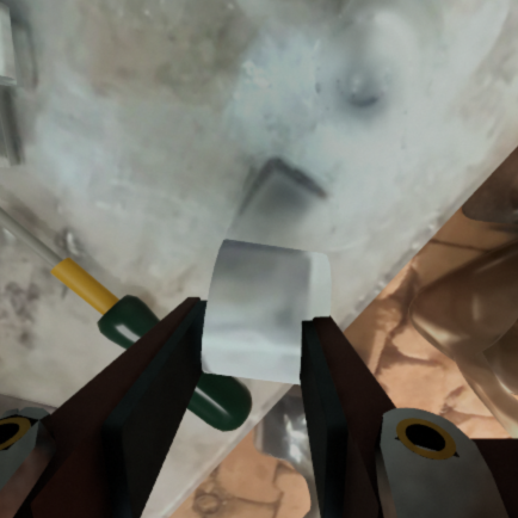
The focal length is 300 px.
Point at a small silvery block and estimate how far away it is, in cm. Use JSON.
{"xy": [261, 343], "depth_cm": 8.2}
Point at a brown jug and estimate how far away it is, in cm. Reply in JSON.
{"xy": [473, 313], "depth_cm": 42.6}
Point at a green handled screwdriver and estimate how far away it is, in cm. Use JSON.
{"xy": [135, 320], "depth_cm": 14.7}
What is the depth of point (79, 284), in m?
0.144
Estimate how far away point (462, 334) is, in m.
0.423
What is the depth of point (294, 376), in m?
0.089
